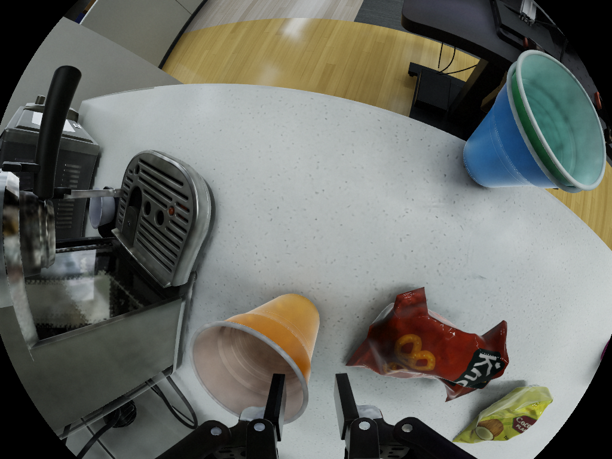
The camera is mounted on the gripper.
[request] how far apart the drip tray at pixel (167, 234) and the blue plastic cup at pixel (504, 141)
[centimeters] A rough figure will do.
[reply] 32 cm
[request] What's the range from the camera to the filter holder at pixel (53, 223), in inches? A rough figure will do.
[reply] 4 in
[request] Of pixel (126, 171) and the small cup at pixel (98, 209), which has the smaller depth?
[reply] pixel (126, 171)
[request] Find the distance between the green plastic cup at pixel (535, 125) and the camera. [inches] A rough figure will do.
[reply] 2 in
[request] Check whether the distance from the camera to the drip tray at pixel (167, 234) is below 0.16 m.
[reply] no
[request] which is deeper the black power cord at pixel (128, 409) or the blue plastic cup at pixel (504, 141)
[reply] the black power cord
